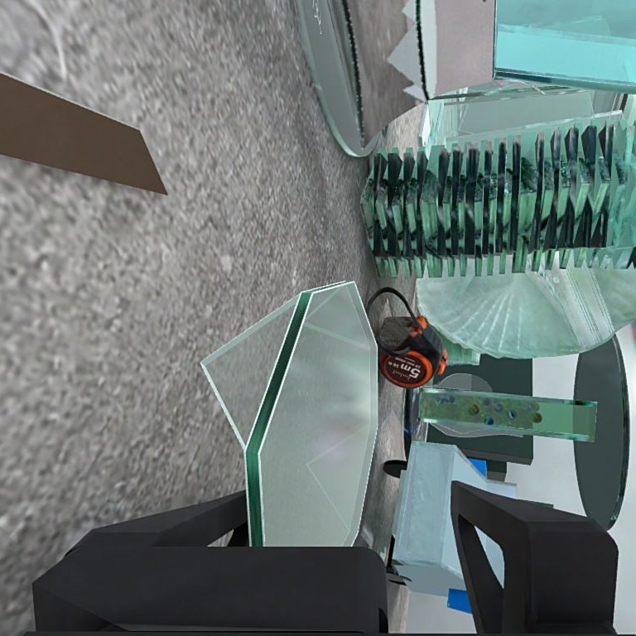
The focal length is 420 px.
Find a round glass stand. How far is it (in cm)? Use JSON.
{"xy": [608, 427], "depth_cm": 52.8}
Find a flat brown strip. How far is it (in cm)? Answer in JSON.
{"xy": [98, 143], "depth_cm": 11.6}
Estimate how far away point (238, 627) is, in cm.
7.4
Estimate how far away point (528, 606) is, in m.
0.095
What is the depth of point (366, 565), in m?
0.087
